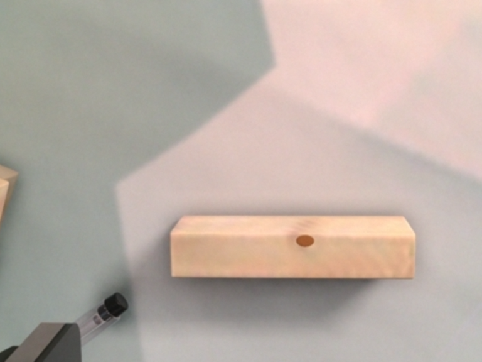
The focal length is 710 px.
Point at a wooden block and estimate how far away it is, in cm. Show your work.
Location: (206, 256)
Opposite edges: (170, 247), (415, 247)
Span in pixels = 415 - 170 = 245 px
Physical span ≈ 7.5 cm
Depth = focal length * physical span / span in pixels = 710 * 7.5 / 245 = 21.7 cm
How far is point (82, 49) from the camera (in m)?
0.234
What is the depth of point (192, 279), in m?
0.246
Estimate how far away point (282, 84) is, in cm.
23.4
